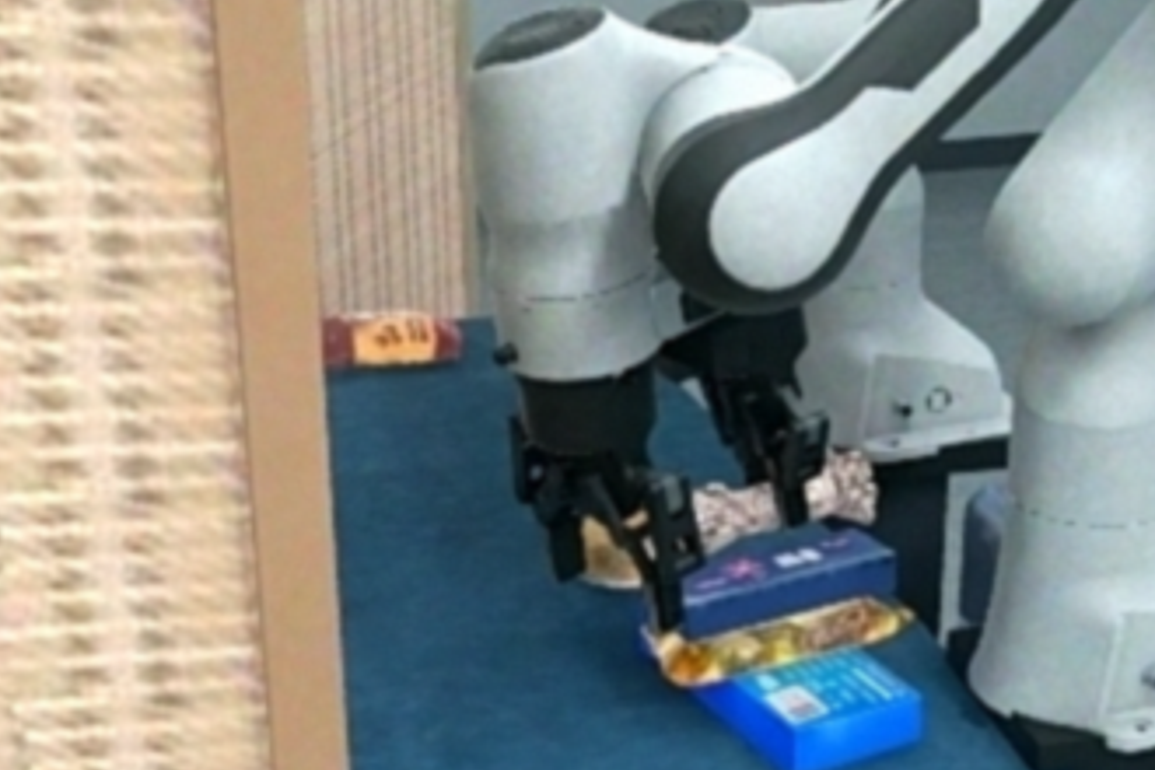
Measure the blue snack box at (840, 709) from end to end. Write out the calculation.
Actual size ≈ 11.8 cm
Endpoints: (738, 733), (913, 692)
Apparent size = √((913 − 738)² + (733 − 692)²) = 180 px
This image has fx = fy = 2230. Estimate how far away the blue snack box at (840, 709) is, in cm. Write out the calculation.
Depth = focal length × actual size / apparent size = 2230 × 11.8 / 180 = 146.2 cm
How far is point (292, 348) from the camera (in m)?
0.721
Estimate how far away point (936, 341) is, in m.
1.884
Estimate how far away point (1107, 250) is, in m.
1.260
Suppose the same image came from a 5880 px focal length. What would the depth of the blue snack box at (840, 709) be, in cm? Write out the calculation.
Depth = focal length × actual size / apparent size = 5880 × 11.8 / 180 = 385.5 cm
